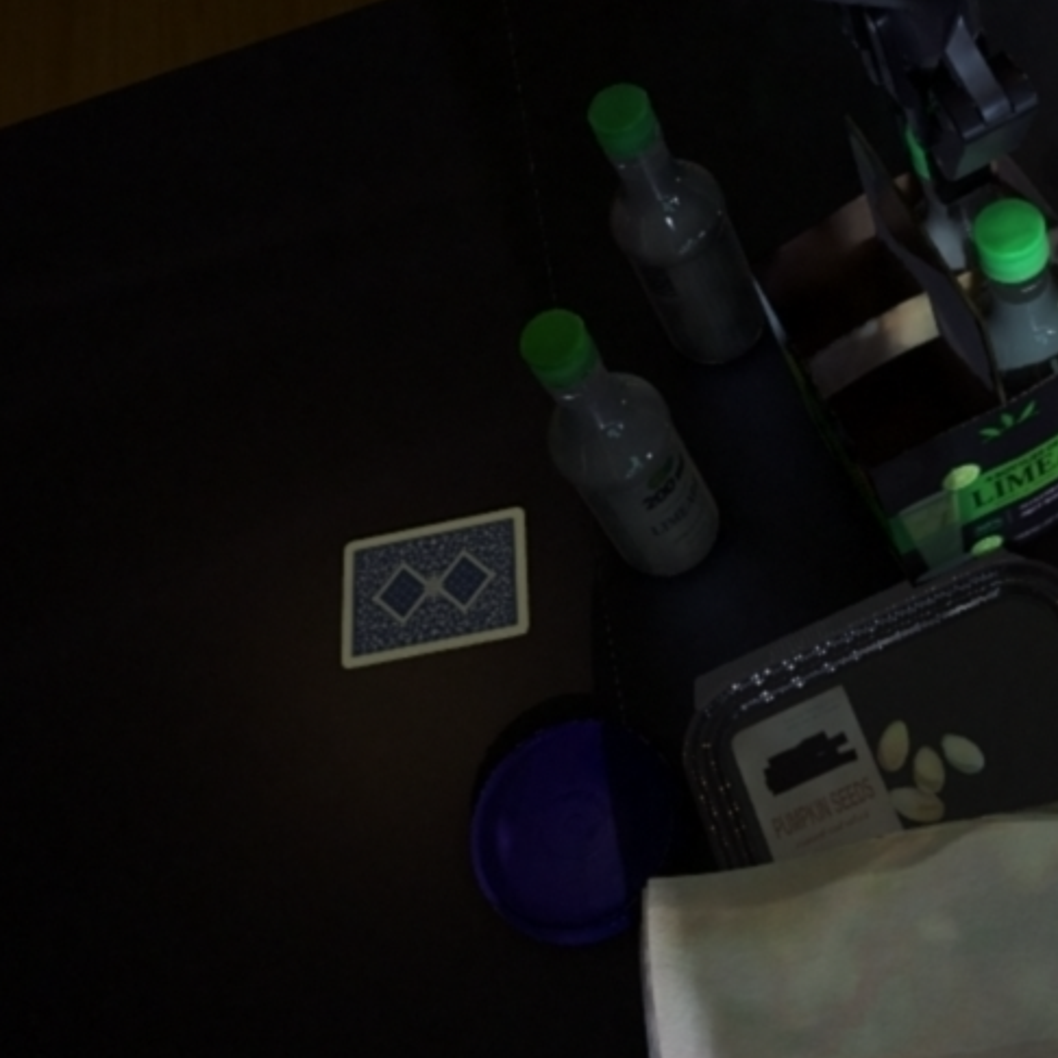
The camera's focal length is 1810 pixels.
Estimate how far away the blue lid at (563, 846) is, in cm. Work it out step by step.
True span ≈ 8.9 cm
Edge pixels: (506, 920), (647, 742)
Apparent span = √((647 - 506)² + (920 - 742)²) = 227 px
Distance from the camera = focal length × true span / apparent span = 1810 × 8.9 / 227 = 71.0 cm
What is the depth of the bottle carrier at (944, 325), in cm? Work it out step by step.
True span ≈ 16.9 cm
Edge pixels: (857, 168), (1056, 524)
Apparent span = √((1056 - 857)² + (524 - 168)²) = 408 px
Distance from the camera = focal length × true span / apparent span = 1810 × 16.9 / 408 = 75.0 cm
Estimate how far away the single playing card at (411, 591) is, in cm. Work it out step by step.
True span ≈ 8.8 cm
Edge pixels: (344, 605), (526, 569)
Apparent span = √((526 - 344)² + (605 - 569)²) = 186 px
Distance from the camera = focal length × true span / apparent span = 1810 × 8.8 / 186 = 85.6 cm
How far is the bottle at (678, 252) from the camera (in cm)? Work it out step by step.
True span ≈ 4.7 cm
Edge pixels: (633, 272), (733, 228)
Apparent span = √((733 - 633)² + (272 - 228)²) = 109 px
Distance from the camera = focal length × true span / apparent span = 1810 × 4.7 / 109 = 78.0 cm
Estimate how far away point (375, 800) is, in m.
0.772
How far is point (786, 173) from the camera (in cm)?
89.2
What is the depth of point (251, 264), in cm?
95.9
